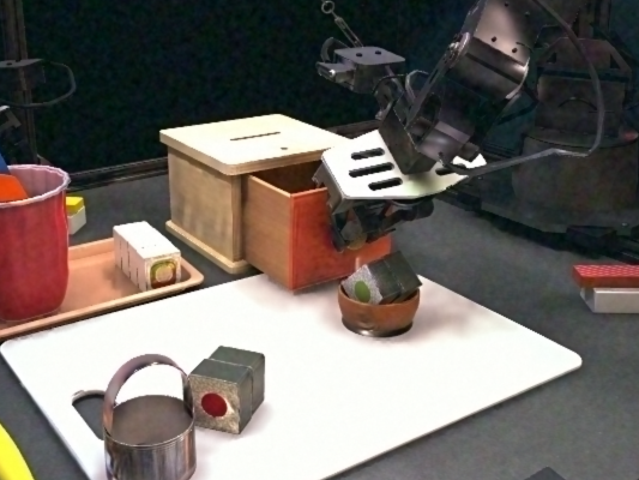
1. Distance of the red cup at pixel (29, 241) from the lens?
A. 110.9 cm
B. 65.4 cm
B
2. Distance of the brown bowl at pixel (353, 321) from the lens?
A. 66.8 cm
B. 21.1 cm
C. 118.8 cm
D. 37.6 cm
A
3. Distance of the point at (76, 397) from the lens?
A. 12.9 cm
B. 21.3 cm
C. 58.0 cm
D. 35.2 cm
C
4. Distance of the silver metal biscuit cutter at pixel (132, 469) from the lens?
A. 24.2 cm
B. 47.5 cm
B
